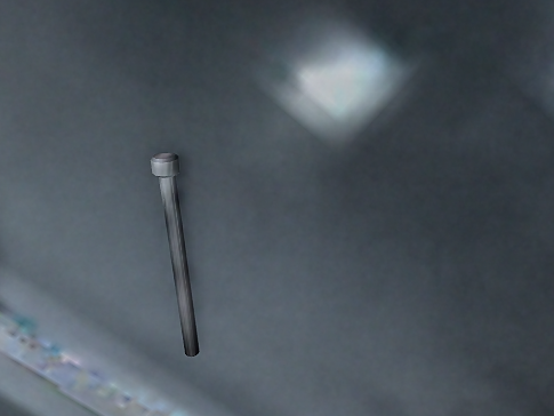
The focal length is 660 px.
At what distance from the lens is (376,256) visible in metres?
0.11

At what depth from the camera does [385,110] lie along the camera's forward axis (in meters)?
0.10

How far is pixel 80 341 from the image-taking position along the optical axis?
0.12 m

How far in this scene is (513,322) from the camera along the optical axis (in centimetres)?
11.3

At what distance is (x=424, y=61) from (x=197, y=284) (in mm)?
51

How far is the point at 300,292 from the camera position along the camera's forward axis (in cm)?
11.2

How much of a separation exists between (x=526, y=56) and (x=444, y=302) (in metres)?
0.04

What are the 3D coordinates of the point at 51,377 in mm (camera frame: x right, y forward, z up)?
(-40, 121, -31)

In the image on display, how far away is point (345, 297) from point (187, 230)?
29 millimetres

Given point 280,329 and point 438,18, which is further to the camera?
point 280,329

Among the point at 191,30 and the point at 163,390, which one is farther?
the point at 163,390

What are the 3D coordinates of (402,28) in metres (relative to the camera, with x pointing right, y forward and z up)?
(0.018, 0.095, 0.026)

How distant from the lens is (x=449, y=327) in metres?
0.11

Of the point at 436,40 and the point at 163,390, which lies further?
the point at 163,390

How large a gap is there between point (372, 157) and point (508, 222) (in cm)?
2.5

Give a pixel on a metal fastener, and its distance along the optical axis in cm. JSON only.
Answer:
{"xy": [165, 168], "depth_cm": 10.1}

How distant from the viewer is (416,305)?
112mm

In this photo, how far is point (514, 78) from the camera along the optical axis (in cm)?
9.7
